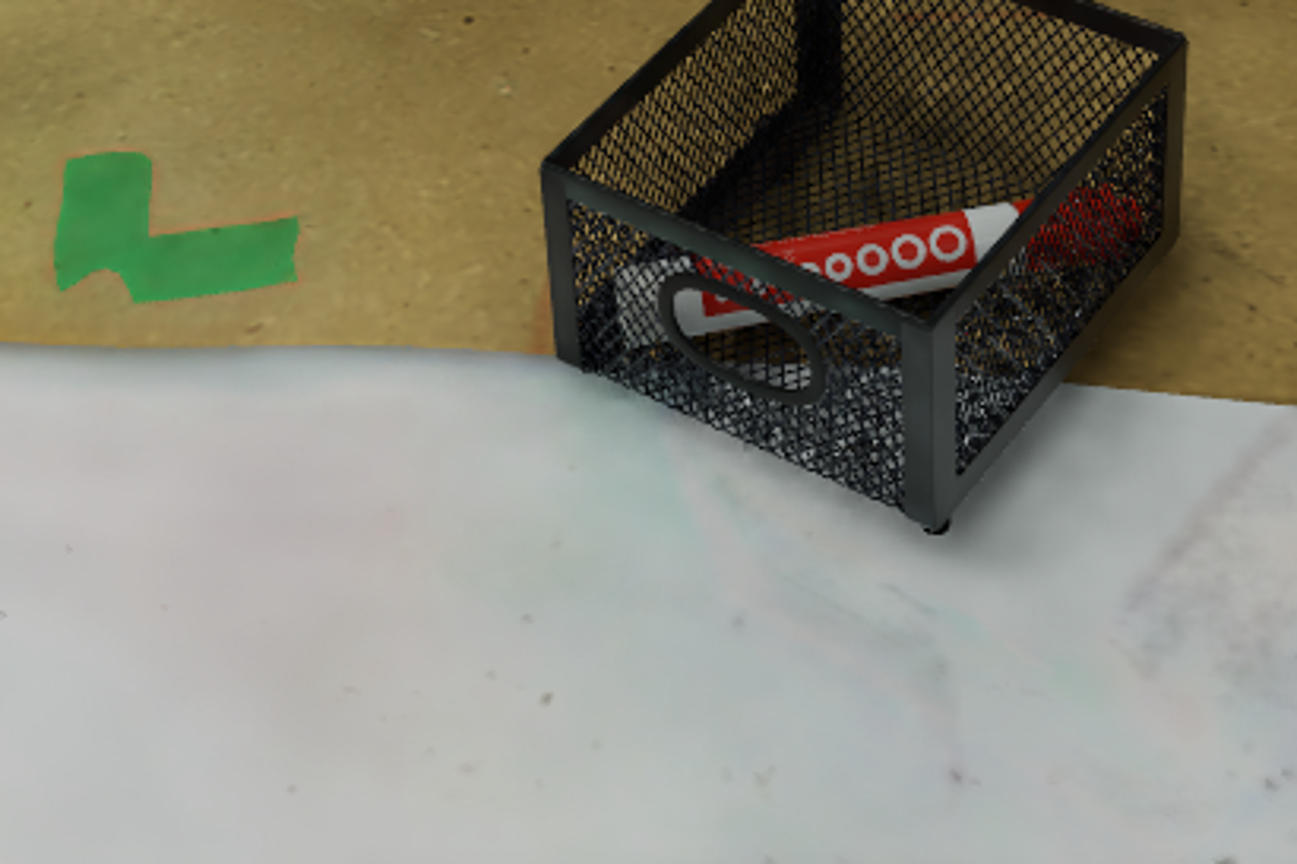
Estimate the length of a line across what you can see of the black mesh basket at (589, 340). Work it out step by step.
Real span: about 12.2 cm
Edge pixels: (626, 82), (1119, 313)
Span in pixels = sqrt((1119 - 626)^2 + (313 - 82)^2) = 544 px
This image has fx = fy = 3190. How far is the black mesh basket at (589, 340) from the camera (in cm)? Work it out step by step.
Distance = focal length * real span / span in pixels = 3190 * 12.2 / 544 = 71.5 cm
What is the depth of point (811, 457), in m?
0.685
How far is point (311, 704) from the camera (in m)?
0.665
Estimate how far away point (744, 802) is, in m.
0.639
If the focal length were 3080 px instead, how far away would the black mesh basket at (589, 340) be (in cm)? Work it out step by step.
Distance = focal length * real span / span in pixels = 3080 * 12.2 / 544 = 69.1 cm
